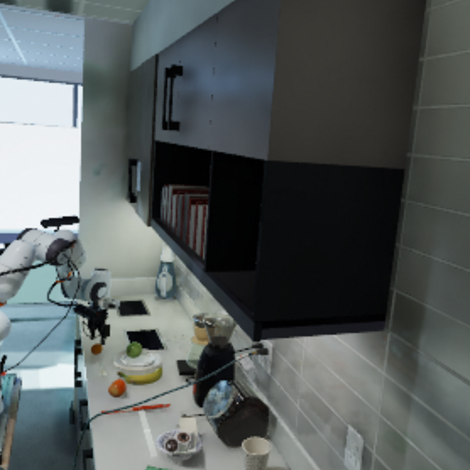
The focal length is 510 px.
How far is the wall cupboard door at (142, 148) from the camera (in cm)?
247.2
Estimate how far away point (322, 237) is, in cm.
110.4
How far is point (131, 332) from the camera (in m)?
2.655
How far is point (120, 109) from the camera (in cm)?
302.8
